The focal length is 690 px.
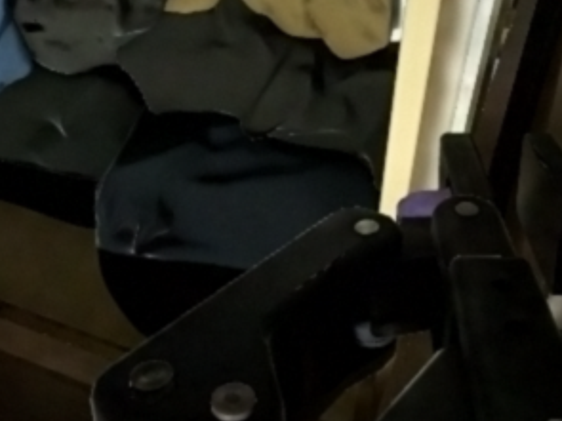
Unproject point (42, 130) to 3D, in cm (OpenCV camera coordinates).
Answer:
(-16.9, -5.9, 50.6)

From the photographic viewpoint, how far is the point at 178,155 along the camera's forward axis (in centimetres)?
41.7

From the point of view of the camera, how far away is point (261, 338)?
94 mm

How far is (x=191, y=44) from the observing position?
0.424 meters

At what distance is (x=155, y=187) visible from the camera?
425 mm

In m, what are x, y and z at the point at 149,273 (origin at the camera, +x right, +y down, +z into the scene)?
(-0.086, 0.040, 0.477)

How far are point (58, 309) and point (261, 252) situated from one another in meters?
0.213

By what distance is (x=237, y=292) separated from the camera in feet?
0.337

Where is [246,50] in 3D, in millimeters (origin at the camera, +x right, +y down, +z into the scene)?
(-20, -96, 405)

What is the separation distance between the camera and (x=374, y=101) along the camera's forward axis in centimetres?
40.5

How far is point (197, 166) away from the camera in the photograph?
0.429 metres

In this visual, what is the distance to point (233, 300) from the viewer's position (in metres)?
0.101

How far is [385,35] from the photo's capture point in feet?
1.255
